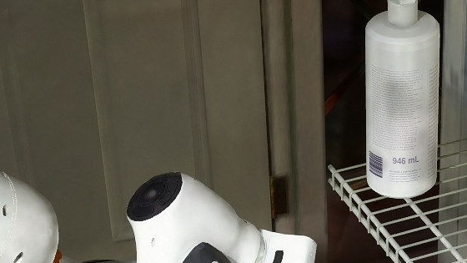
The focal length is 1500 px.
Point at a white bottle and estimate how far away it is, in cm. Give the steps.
Position in the image: (400, 51)
Edge pixels: (366, 99), (438, 99)
Size in pixels = 438 - 366 = 72 px
Physical size ~ 8.0 cm
Depth = focal length * physical size / size in pixels = 1500 * 8.0 / 72 = 166.7 cm
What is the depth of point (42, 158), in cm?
294.4
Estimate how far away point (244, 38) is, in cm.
293.2
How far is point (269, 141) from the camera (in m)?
3.113
